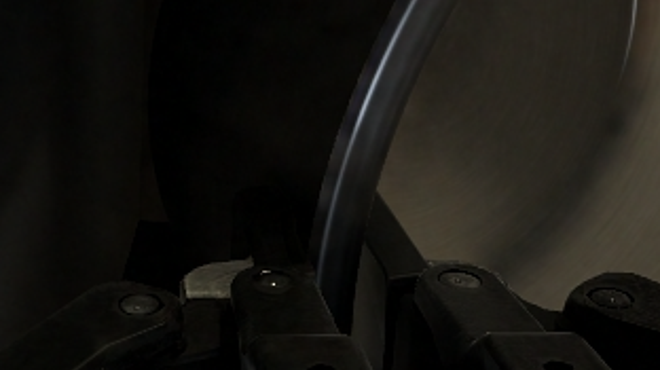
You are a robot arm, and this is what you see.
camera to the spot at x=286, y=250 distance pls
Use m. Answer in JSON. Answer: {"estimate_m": 0.146}
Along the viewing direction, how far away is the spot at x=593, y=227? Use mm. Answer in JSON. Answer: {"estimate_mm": 333}
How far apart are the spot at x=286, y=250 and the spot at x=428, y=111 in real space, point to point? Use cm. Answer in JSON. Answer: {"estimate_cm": 15.9}
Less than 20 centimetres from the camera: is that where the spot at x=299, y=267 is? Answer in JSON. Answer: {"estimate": true}
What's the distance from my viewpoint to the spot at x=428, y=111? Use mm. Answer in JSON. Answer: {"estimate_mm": 299}
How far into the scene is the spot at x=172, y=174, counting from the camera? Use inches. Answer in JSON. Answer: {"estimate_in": 8.7}
